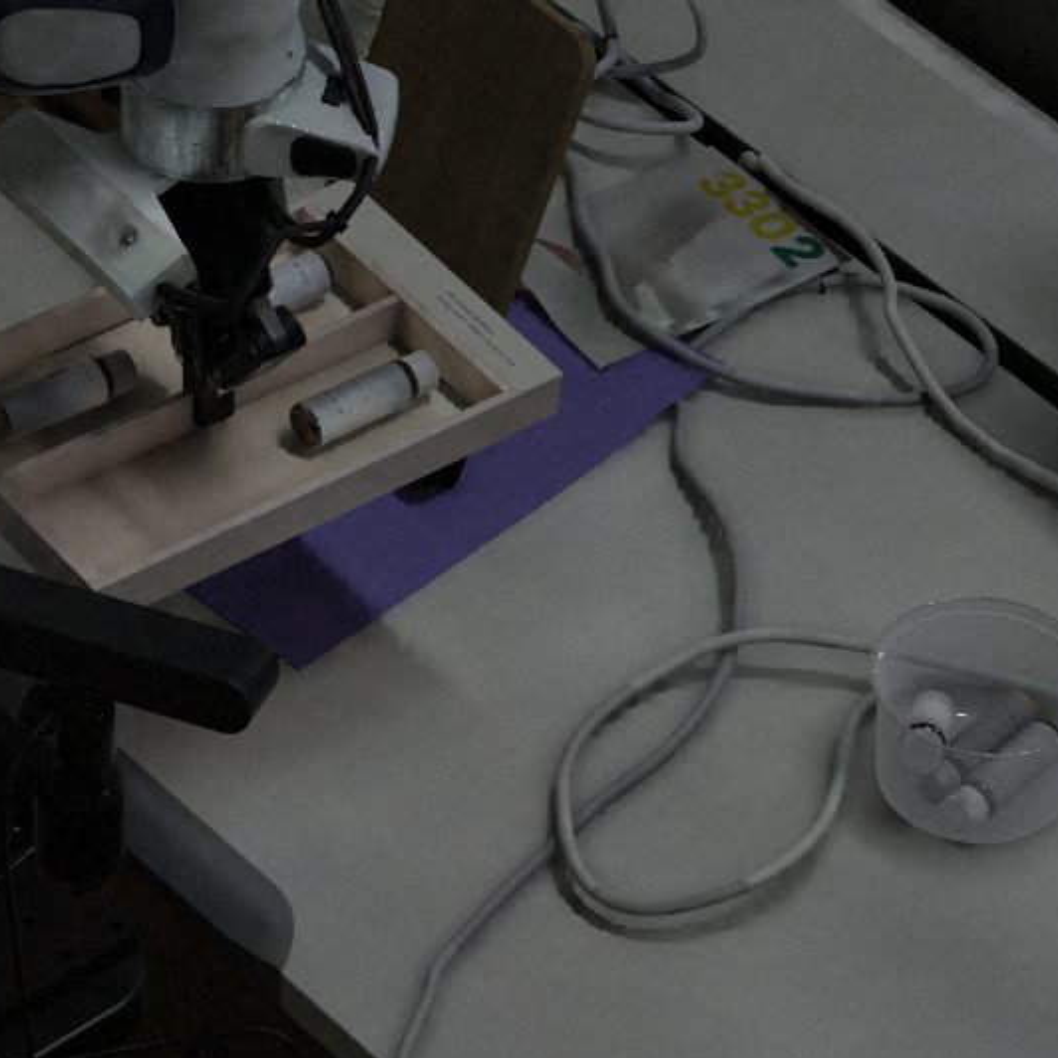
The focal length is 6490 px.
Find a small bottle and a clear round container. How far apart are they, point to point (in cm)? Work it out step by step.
Small bottle: at (356, 398), depth ~ 321.4 cm
Clear round container: at (979, 810), depth ~ 325.0 cm
Difference across the image ~ 37.2 cm
Depth difference = 325.0 - 321.4 = 3.6 cm
Total distance = sqrt(difference across the image**2 + depth difference**2) = sqrt(37.2**2 + 3.6**2) = 37.4 cm
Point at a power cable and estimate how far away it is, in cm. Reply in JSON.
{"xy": [695, 122], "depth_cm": 363.6}
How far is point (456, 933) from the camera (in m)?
3.21
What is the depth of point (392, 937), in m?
3.21
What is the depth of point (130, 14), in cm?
298.2
